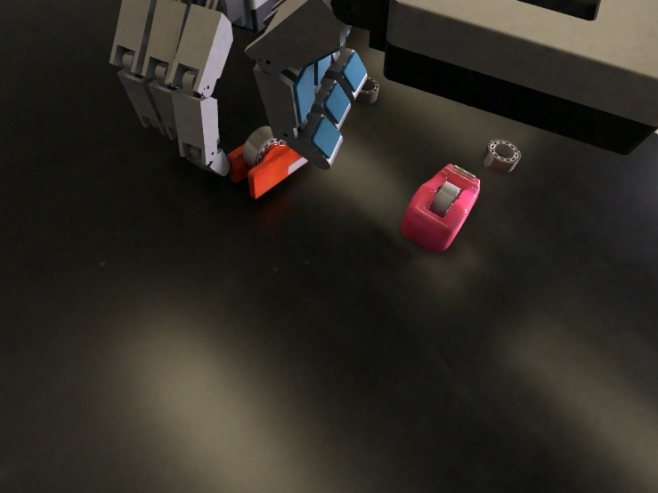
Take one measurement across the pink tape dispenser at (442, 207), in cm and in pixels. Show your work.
True size ≈ 5.4 cm
Edges: (416, 191), (464, 220)
Apparent size = √((464 - 416)² + (220 - 191)²) = 56 px
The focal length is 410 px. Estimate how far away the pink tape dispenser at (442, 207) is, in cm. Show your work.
Distance = focal length × true size / apparent size = 410 × 5.4 / 56 = 39.5 cm
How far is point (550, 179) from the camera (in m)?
0.50
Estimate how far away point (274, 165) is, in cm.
39.2
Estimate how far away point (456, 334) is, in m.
0.37
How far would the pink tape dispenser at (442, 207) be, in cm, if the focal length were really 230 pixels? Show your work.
Distance = focal length × true size / apparent size = 230 × 5.4 / 56 = 22.2 cm
